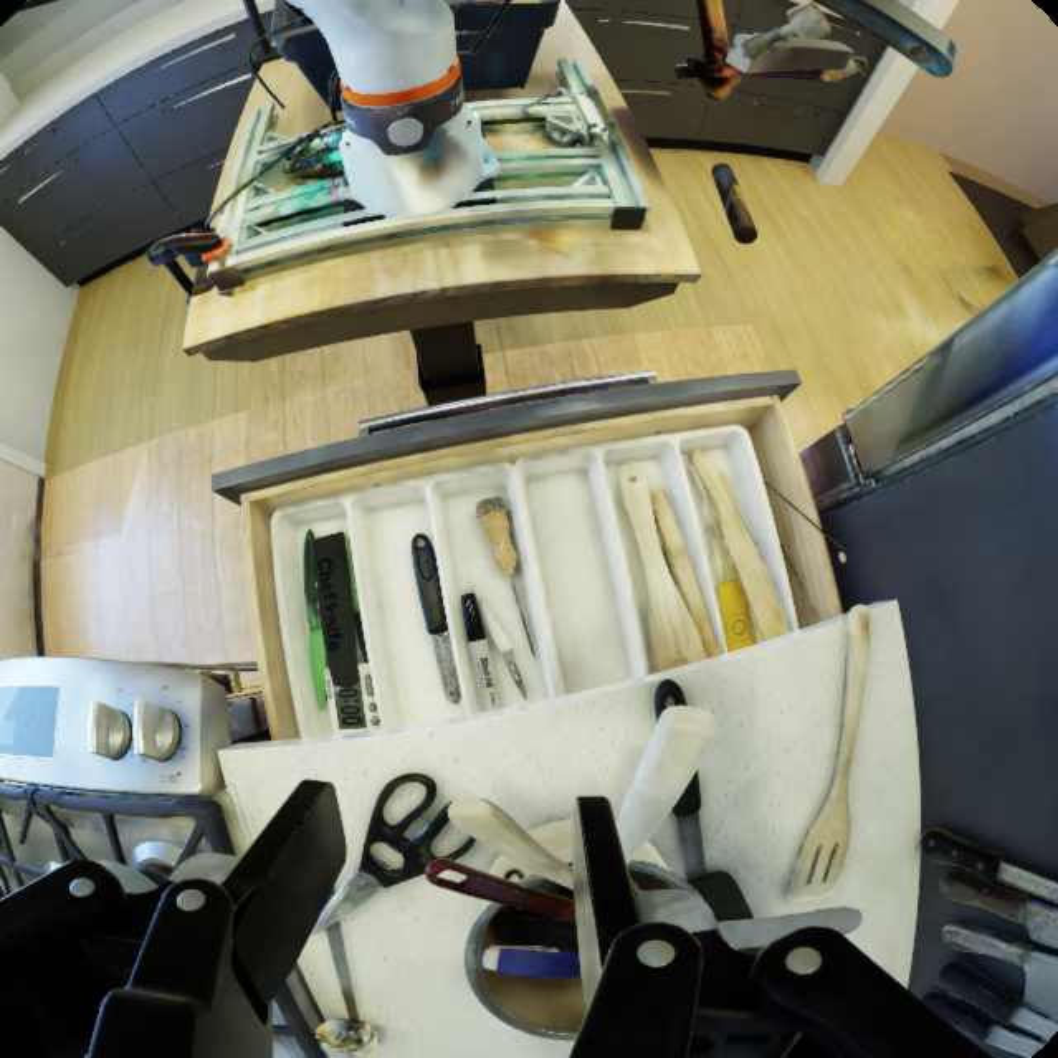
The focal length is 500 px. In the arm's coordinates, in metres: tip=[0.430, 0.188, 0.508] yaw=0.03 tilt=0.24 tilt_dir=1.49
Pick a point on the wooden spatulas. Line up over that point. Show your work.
Wooden spatulas: at (676, 648)
Where the gripper would land: (503, 669)
Error right in the image ≈ 0.183 m
Error up in the image ≈ 0.023 m
Image right, in the arm's axes = (cos(yaw), sin(yaw)) = (cos(0.03), sin(0.03)) = (1.000, 0.030)
Image up, in the arm's axes = (-sin(yaw), cos(yaw)) = (-0.030, 1.000)
Move = error right * image right + error up * image up = 0.183 * (1.000, 0.030) + 0.023 * (-0.030, 1.000) = (0.182, 0.028) m
New position = tip + move = (0.430, 0.188) + (0.182, 0.028) = (0.612, 0.216) m
Distance to move = sqrt(0.182^2 + 0.028^2) = 0.184 m
Already lined up (within 0.02 m)? 0.184 >= 0.02, so no
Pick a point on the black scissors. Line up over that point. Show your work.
Black scissors: at (415, 853)
Where the gripper would land: (503, 669)
Error right in the image ≈ -0.068 m
Error up in the image ≈ -0.147 m
Image right, in the arm's axes = (cos(yaw), sin(yaw)) = (cos(0.03), sin(0.03)) = (1.000, 0.030)
Image up, in the arm's axes = (-sin(yaw), cos(yaw)) = (-0.030, 1.000)
Move = error right * image right + error up * image up = -0.068 * (1.000, 0.030) + (-0.147) * (-0.030, 1.000) = (-0.064, -0.149) m
New position = tip + move = (0.430, 0.188) + (-0.064, -0.149) = (0.366, 0.039) m
Distance to move = sqrt((-0.064)^2 + (-0.149)^2) = 0.162 m
Already lined up (within 0.02 m)? 0.162 >= 0.02, so no
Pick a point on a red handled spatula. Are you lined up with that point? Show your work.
Red handled spatula: at (480, 881)
Where the gripper would land: (503, 669)
Error right in the image ≈ -0.008 m
Error up in the image ≈ -0.109 m
Image right, in the arm's axes = (cos(yaw), sin(yaw)) = (cos(0.03), sin(0.03)) = (1.000, 0.030)
Image up, in the arm's axes = (-sin(yaw), cos(yaw)) = (-0.030, 1.000)
Move = error right * image right + error up * image up = -0.008 * (1.000, 0.030) + (-0.109) * (-0.030, 1.000) = (-0.005, -0.109) m
New position = tip + move = (0.430, 0.188) + (-0.005, -0.109) = (0.425, 0.079) m
Distance to move = sqrt((-0.005)^2 + (-0.109)^2) = 0.109 m
Lined up (within 0.02 m)? 0.109 >= 0.02, so no
